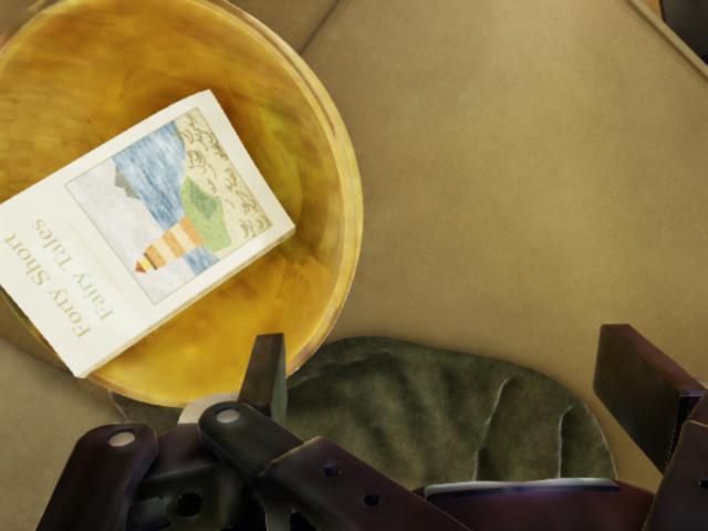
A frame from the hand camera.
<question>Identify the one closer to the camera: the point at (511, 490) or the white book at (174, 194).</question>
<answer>The point at (511, 490) is in front.</answer>
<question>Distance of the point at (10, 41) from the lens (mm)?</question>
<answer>The depth is 365 mm.</answer>
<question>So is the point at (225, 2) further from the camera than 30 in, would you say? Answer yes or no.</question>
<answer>no</answer>
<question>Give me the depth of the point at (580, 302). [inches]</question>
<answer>Close to 21 in.</answer>
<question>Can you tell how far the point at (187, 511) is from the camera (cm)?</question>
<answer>The point at (187, 511) sits about 11 cm away.</answer>
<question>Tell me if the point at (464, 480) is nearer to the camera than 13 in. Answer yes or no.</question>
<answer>no</answer>
